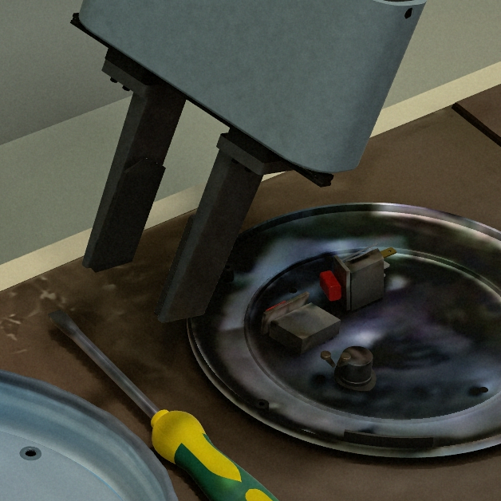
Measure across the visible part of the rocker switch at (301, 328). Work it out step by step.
Physical size ≈ 2.7 cm
Edges: (286, 301), (311, 347)
Apparent size = √((311 − 286)² + (347 − 301)²) = 52 px
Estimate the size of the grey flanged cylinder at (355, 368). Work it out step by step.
Physical size ≈ 2.2 cm
Edges: (355, 346), (355, 391)
Apparent size = 391 − 346 = 45 px
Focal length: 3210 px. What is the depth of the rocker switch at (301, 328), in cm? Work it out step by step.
Depth = focal length × physical size / apparent size = 3210 × 2.7 / 52 = 166.7 cm
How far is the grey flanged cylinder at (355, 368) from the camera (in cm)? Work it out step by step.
Depth = focal length × physical size / apparent size = 3210 × 2.2 / 45 = 156.9 cm
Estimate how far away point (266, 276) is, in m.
1.63
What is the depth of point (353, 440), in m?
1.52
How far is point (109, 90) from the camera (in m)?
2.84
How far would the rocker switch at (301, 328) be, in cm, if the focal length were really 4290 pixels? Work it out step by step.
Depth = focal length × physical size / apparent size = 4290 × 2.7 / 52 = 222.8 cm
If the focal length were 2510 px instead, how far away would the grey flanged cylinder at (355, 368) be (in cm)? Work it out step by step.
Depth = focal length × physical size / apparent size = 2510 × 2.2 / 45 = 122.7 cm
